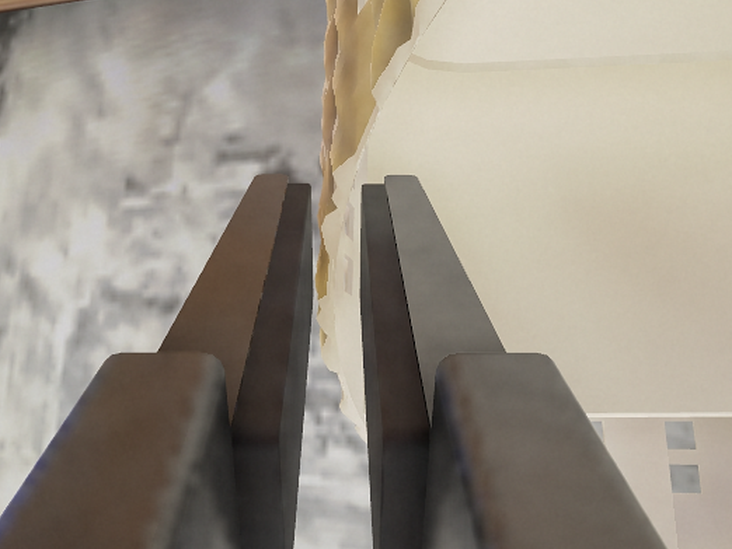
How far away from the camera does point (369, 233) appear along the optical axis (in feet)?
0.22

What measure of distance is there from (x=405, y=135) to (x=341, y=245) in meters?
0.03

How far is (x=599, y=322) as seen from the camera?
0.10 metres

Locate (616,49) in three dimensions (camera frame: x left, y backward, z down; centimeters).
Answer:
(-2.7, -6.9, -2.4)

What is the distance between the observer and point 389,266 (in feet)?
0.20

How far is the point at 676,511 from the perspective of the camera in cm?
12.8

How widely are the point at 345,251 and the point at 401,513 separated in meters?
0.05

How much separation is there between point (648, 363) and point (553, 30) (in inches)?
2.09

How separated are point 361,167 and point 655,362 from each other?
5.4 centimetres

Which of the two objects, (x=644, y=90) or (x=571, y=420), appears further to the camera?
(x=644, y=90)

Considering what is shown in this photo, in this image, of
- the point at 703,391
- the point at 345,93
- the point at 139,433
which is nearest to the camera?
the point at 139,433

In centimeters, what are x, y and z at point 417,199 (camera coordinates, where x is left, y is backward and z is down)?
(-0.6, -7.6, -0.9)

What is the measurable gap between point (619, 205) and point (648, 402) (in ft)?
0.10

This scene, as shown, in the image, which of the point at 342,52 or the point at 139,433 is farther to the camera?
the point at 342,52

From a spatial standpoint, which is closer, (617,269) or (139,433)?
(139,433)

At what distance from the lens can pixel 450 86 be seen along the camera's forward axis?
10.7 centimetres

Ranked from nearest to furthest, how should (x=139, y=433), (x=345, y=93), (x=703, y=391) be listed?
1. (x=139, y=433)
2. (x=345, y=93)
3. (x=703, y=391)

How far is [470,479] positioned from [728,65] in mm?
103

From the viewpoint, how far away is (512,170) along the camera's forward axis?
104 millimetres

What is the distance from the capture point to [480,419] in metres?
0.03

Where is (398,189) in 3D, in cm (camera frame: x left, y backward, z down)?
(-0.4, -7.9, -1.1)

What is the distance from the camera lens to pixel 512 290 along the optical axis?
100mm

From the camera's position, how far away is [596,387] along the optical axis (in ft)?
0.32
